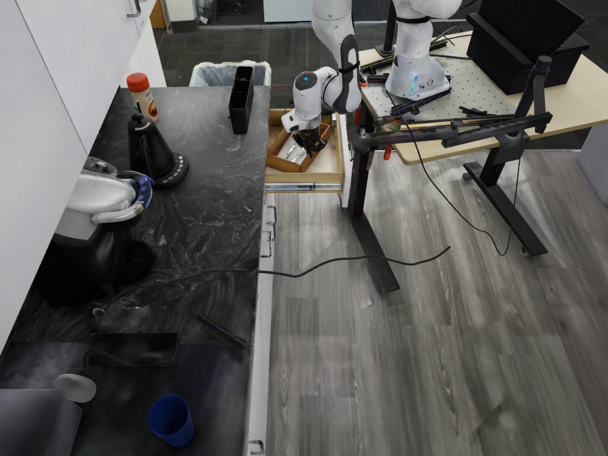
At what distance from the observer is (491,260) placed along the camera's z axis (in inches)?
91.67

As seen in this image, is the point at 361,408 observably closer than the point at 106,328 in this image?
No

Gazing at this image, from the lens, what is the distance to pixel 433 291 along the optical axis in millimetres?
2209

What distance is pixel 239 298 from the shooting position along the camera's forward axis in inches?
46.27

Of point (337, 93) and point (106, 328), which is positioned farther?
point (337, 93)

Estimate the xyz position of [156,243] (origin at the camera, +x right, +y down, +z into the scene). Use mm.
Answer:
(-424, 46, 1285)

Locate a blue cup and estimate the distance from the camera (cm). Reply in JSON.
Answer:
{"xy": [179, 432], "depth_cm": 85.5}

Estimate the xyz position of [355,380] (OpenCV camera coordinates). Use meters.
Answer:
(0.214, 0.637, 1.925)

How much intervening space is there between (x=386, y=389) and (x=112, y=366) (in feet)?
3.970

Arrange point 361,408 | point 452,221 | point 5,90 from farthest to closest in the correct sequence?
point 452,221, point 361,408, point 5,90

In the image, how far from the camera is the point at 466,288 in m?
2.223

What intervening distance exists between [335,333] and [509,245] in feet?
3.397

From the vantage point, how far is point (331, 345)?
2022 millimetres

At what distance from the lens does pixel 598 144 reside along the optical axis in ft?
8.539

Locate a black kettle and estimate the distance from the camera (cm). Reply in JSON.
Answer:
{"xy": [142, 161], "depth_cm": 135.9}

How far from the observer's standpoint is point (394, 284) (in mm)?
2126

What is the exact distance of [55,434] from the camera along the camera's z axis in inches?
33.89

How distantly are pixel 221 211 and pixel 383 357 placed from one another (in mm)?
1055

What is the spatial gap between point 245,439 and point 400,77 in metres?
1.248
